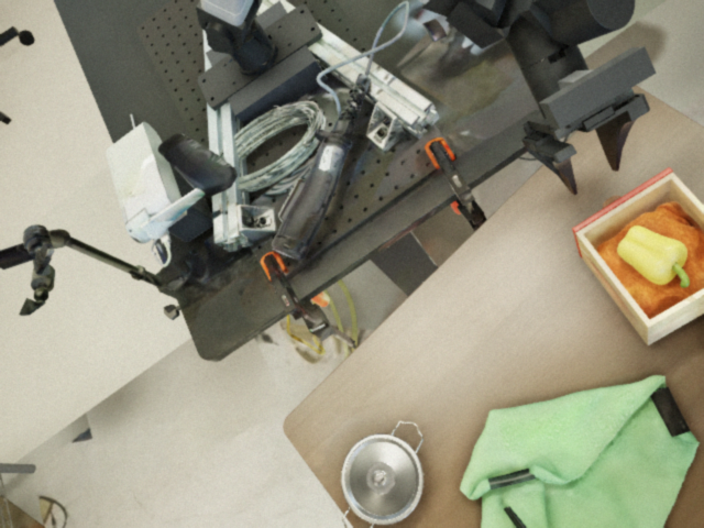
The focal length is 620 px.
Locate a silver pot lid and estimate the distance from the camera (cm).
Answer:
(386, 479), 70.2 cm

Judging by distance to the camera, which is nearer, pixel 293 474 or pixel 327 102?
pixel 327 102

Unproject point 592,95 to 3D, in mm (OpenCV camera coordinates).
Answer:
(205, -144, 526)

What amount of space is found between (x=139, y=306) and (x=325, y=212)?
4.050 feet

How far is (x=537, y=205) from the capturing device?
774 millimetres

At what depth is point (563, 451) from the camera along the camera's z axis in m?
0.667

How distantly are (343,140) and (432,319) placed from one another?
0.261 m

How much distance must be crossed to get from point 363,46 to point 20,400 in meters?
1.635

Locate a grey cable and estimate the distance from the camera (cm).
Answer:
(370, 62), 83.9 cm

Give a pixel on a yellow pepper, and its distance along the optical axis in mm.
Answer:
(657, 251), 610 mm

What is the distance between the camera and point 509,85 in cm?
81.9

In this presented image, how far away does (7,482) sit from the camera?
72.37 inches

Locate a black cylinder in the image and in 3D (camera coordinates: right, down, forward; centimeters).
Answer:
[293, 215], at (-7.7, -6.4, 80.4)

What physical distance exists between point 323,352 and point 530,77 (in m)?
0.991

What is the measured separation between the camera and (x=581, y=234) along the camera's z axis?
654 millimetres

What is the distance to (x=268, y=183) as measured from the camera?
2.899 ft

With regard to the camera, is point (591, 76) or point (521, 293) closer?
point (591, 76)

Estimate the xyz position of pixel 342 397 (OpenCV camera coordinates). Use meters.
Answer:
(-0.012, 0.170, 0.785)

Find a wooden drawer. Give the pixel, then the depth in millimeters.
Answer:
[661, 189], 646 millimeters

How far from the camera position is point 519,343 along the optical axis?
72.9 centimetres

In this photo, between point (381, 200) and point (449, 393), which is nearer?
point (449, 393)

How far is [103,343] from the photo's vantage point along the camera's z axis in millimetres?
1873
